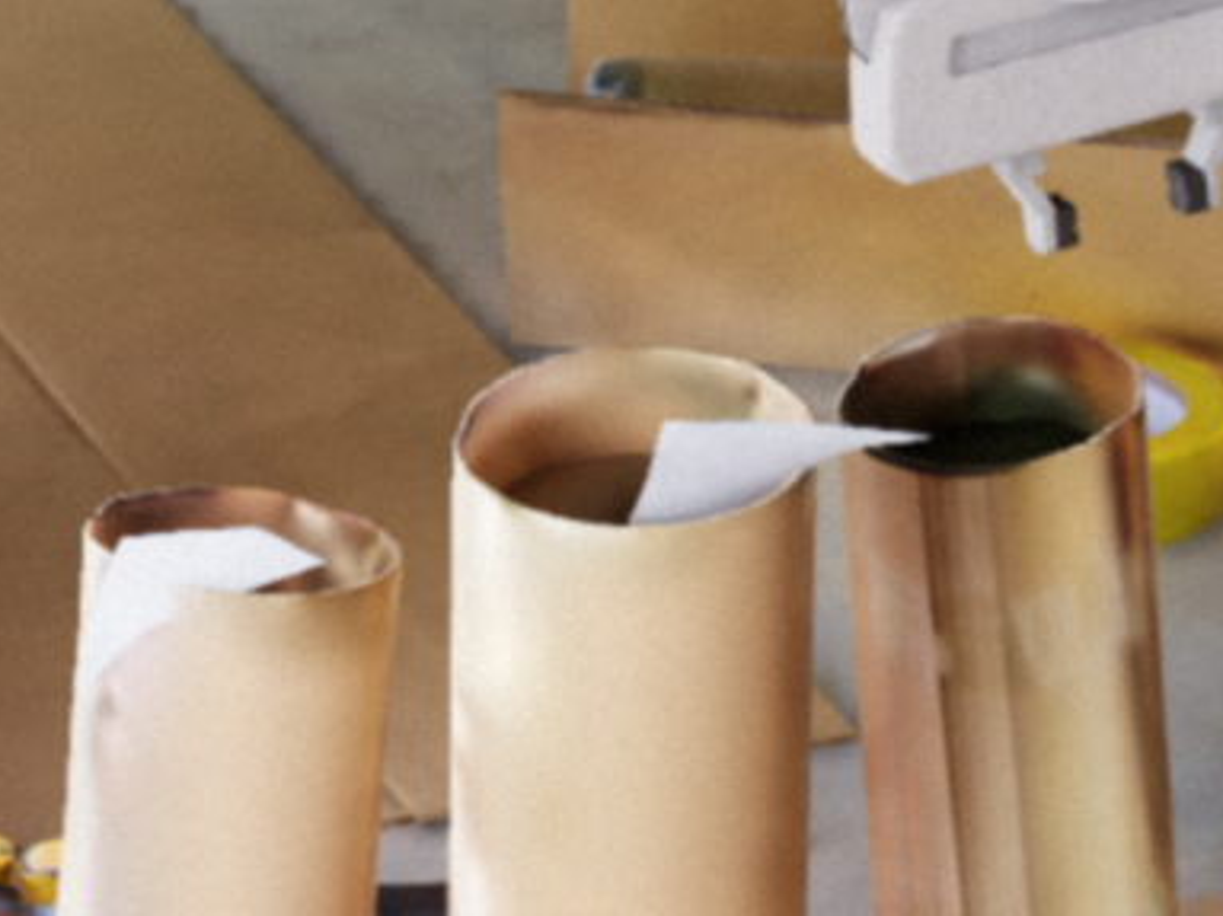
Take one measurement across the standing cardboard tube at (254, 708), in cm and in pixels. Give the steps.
Actual size ~ 11.5 cm
Endpoints: (73, 695), (385, 718)
Size in the image = sqrt((385 - 73)**2 + (718 - 695)**2) = 313 px
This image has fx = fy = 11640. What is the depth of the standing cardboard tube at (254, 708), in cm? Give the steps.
Distance from the camera = focal length * actual size / size in the image = 11640 * 11.5 / 313 = 427.7 cm
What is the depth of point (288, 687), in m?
4.244
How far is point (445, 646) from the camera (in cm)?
488.2
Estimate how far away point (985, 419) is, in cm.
449.6
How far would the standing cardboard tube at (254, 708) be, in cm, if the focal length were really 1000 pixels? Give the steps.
Distance from the camera = focal length * actual size / size in the image = 1000 * 11.5 / 313 = 36.7 cm
